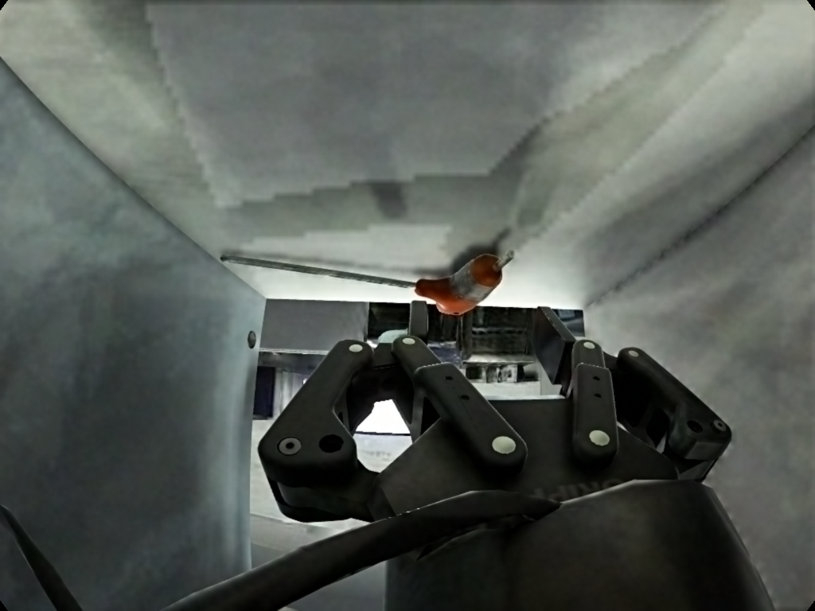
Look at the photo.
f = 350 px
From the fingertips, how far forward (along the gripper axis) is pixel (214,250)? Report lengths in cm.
3.8cm from the fingertips.
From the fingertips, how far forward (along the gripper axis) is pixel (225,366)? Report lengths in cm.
3.2cm from the fingertips.
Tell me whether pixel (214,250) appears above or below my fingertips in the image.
Pixel (214,250) appears above the fingertips in the image.
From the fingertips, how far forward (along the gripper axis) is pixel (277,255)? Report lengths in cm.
4.5cm from the fingertips.
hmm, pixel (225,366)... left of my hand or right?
I'm going with left.
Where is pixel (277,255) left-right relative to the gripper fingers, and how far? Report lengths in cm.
That's 11.9cm to the left.
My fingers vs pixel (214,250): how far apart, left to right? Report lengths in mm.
162mm to the left, approximately.
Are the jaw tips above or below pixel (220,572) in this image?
The jaw tips appear above pixel (220,572) in the image.
